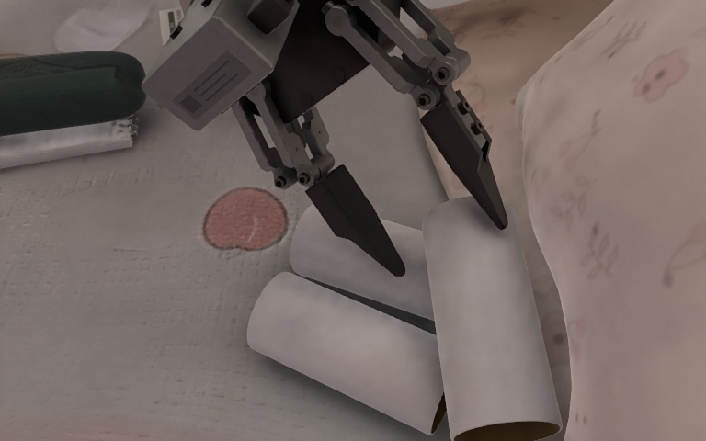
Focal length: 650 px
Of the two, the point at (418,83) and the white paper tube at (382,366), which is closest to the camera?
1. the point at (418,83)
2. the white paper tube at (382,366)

1.

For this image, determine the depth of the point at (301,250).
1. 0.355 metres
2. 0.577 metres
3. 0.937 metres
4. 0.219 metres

1.

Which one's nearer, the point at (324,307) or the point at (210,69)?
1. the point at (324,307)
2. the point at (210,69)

2.

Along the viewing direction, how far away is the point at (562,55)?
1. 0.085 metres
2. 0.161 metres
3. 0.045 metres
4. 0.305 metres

4.

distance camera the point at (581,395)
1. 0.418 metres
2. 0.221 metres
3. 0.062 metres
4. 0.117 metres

2.

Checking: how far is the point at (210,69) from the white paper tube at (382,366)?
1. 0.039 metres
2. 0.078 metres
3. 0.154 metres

3.

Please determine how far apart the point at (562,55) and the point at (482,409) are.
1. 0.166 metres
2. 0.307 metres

1.

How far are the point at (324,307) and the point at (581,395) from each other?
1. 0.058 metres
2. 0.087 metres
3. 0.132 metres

3.

